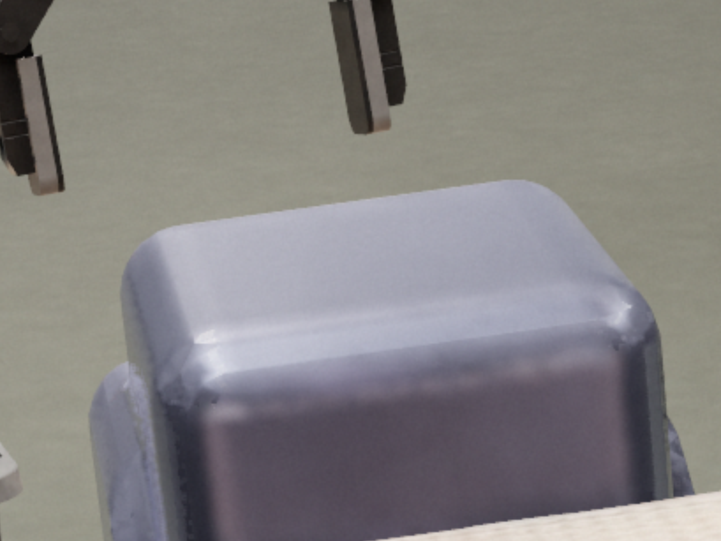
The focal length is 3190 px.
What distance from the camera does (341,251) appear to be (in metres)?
1.359

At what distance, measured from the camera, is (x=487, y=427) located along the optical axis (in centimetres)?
127.3

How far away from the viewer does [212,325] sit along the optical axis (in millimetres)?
1279

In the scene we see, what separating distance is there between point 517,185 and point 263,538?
240 millimetres

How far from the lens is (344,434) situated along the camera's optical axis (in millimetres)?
1265

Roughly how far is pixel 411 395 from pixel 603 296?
88 millimetres

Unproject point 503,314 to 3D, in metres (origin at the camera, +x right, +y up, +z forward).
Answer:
(0.057, -0.018, 1.274)

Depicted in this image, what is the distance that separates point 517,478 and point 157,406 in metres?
0.147

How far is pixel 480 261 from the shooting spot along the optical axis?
4.346 ft

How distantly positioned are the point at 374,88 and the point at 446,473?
423 mm

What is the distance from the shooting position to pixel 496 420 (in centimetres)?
127.3

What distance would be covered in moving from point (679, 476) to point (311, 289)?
188mm

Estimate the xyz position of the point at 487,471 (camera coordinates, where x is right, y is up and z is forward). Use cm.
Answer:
(5.1, -8.0, 127.9)

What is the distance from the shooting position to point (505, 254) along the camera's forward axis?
133.1 cm

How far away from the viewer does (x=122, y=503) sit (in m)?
1.361

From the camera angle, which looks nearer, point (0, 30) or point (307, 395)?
point (0, 30)

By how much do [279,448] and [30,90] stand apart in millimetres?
430

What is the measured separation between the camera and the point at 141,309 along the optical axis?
135.1 cm

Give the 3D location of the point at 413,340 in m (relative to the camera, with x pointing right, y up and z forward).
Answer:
(0.021, -0.028, 1.267)
